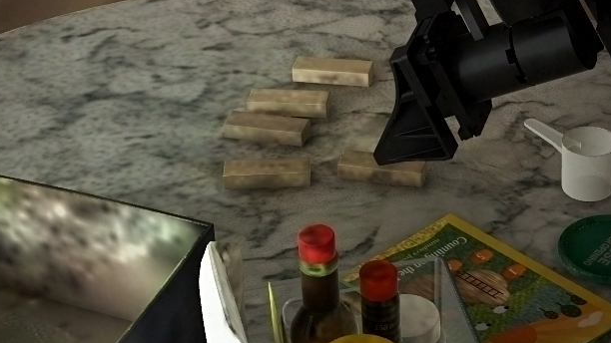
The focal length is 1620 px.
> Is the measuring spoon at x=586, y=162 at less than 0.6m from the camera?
No
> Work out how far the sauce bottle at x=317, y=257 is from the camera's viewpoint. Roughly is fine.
About 1.0m
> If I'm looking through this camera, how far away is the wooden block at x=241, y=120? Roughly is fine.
About 1.5m
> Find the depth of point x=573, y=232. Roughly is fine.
About 1.3m
